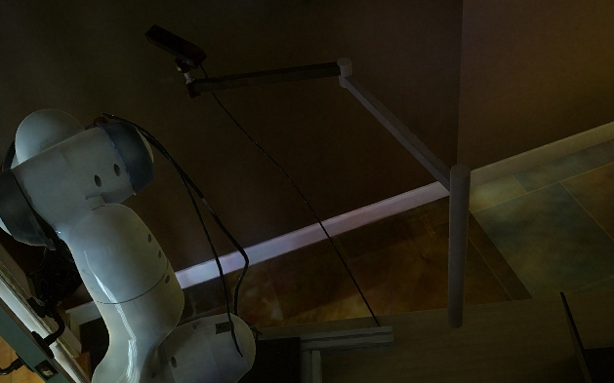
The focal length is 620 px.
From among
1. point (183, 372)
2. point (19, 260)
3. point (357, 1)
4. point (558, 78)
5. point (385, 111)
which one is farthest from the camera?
point (558, 78)

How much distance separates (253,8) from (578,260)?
1.499m

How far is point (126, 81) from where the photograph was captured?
180.5 centimetres

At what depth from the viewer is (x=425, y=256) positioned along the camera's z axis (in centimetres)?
241.6

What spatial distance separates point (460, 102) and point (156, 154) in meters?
1.111

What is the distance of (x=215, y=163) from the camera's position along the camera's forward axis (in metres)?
2.113

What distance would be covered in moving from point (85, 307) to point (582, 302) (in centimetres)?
178.3

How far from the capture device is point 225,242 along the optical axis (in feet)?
7.833

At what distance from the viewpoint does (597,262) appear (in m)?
2.285

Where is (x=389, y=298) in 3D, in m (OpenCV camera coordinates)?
(0.309, 0.400, 2.307)

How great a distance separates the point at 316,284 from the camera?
7.876ft

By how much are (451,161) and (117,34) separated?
4.558ft

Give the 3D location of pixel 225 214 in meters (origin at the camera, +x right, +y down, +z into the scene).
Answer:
(-0.300, 0.087, 2.292)

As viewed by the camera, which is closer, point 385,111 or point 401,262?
point 385,111

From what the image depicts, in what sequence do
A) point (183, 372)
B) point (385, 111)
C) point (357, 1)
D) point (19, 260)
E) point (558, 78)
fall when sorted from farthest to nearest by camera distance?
point (558, 78) > point (19, 260) > point (357, 1) > point (385, 111) > point (183, 372)

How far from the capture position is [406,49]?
204.7cm

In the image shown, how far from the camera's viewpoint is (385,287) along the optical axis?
2.343m

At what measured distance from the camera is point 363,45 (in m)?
1.983

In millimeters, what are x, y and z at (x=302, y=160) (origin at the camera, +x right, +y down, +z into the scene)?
(-18, -113, 2230)

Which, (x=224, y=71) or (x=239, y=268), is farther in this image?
(x=239, y=268)

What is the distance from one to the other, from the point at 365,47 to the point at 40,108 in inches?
39.52

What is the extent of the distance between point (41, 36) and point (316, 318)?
1.325m

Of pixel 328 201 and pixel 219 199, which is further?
pixel 328 201
